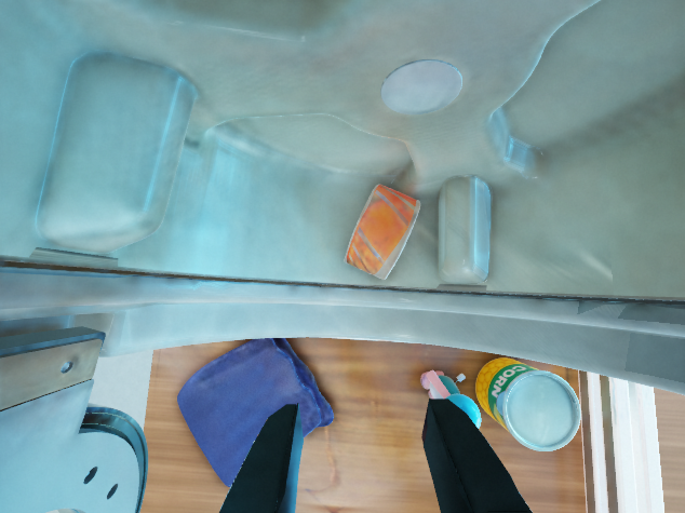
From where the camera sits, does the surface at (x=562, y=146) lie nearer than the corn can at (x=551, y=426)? Yes.
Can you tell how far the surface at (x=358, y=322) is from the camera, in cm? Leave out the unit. 22.0
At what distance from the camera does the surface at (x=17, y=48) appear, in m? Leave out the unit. 0.071
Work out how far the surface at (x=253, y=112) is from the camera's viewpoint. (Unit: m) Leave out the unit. 0.121
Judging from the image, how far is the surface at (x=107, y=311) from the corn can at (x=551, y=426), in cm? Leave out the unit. 33.4
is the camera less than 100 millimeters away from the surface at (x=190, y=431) No.
